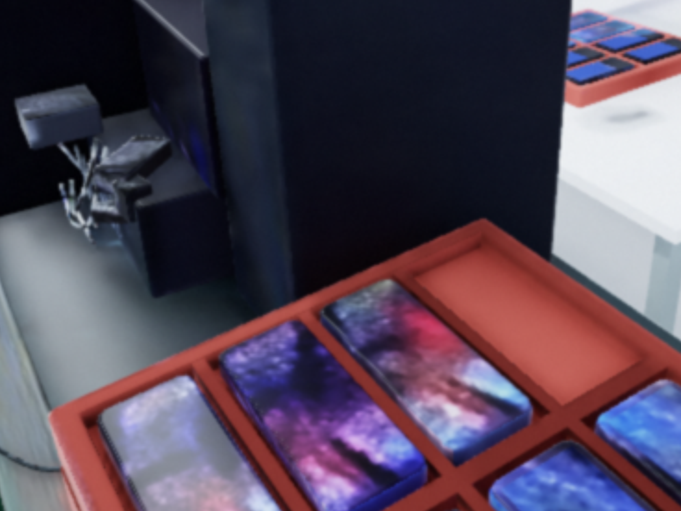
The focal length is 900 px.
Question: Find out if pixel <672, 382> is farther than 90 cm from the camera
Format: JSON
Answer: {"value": false}

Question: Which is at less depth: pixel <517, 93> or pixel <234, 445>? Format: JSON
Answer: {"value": "pixel <234, 445>"}

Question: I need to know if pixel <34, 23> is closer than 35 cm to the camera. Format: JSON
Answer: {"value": false}

